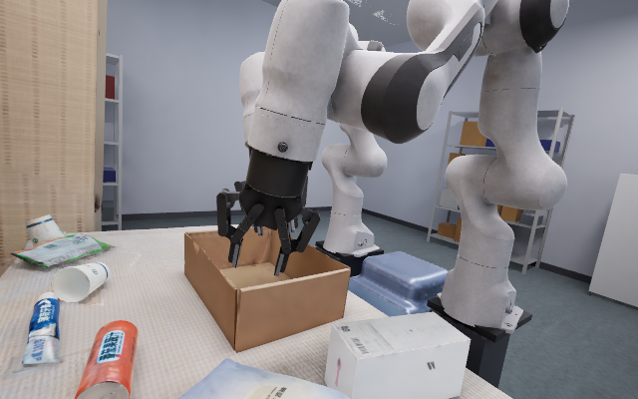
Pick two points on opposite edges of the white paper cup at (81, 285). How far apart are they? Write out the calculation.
True size ≈ 7.4 cm
Opposite edges: (78, 265), (83, 299)
Size in pixels = sqrt((83 - 78)^2 + (299 - 265)^2) = 34 px
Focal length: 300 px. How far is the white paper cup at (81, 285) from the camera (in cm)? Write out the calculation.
Depth = focal length * true size / size in pixels = 300 * 7.4 / 34 = 65.3 cm
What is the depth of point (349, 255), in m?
1.061
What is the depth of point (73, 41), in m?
1.004
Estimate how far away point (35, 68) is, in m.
0.956
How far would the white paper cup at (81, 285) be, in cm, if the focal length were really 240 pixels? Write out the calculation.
Depth = focal length * true size / size in pixels = 240 * 7.4 / 34 = 52.2 cm
